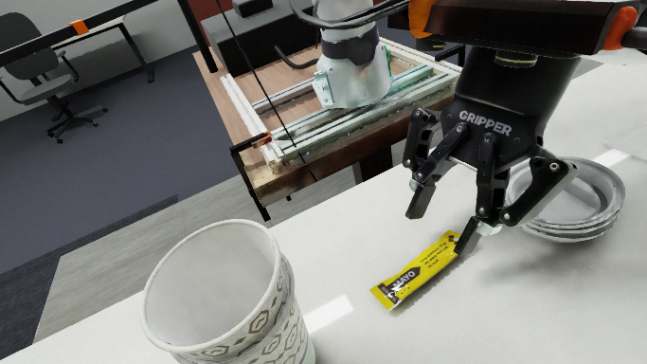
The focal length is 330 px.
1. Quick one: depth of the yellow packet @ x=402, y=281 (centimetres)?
30.7 centimetres.
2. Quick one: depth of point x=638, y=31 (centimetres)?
14.5 centimetres.
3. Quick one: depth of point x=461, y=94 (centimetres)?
26.5 centimetres.
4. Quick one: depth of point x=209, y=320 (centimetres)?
24.7 centimetres.
